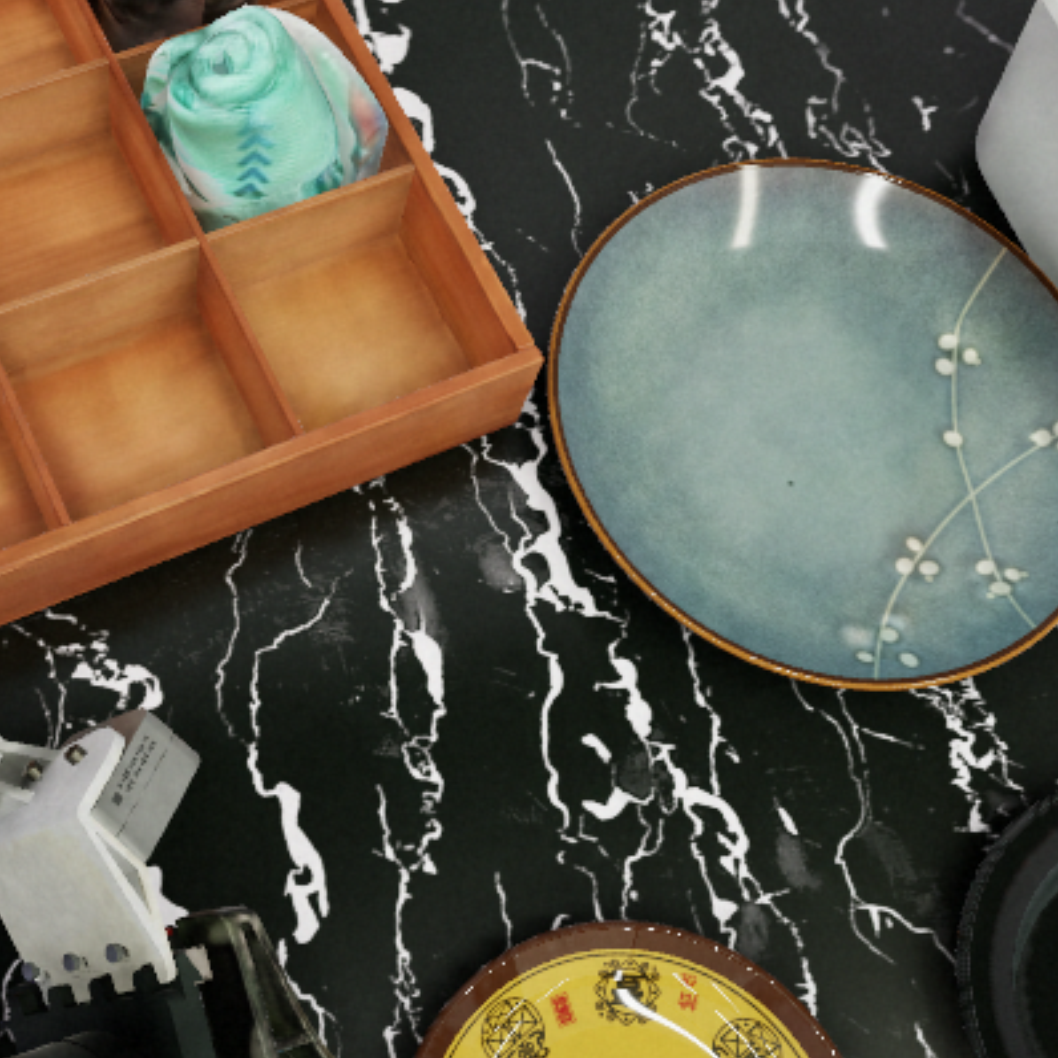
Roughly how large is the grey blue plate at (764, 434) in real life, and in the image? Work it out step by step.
Actual size ≈ 21.5 cm
Edge pixels: (624, 212), (1047, 635)
Apparent size = √((1047 - 624)² + (635 - 212)²) = 598 px
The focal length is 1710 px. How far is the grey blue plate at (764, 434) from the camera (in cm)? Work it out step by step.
Distance = focal length · actual size / apparent size = 1710 · 21.5 / 598 = 61.5 cm
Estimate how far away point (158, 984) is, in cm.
44.4
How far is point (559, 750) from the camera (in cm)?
59.3
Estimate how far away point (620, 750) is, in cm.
59.5
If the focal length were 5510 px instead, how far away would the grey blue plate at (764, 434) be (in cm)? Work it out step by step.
Distance = focal length · actual size / apparent size = 5510 · 21.5 / 598 = 198.1 cm
